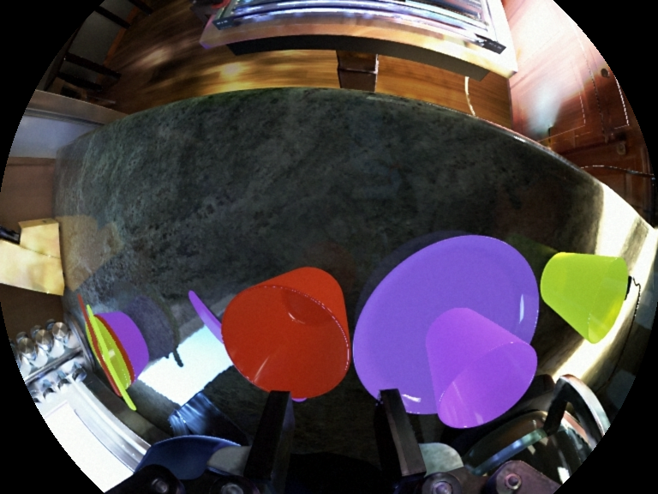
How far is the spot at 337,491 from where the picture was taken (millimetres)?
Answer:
214
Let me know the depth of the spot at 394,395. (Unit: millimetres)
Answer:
65
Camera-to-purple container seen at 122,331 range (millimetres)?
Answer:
210
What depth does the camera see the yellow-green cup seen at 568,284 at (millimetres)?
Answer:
118
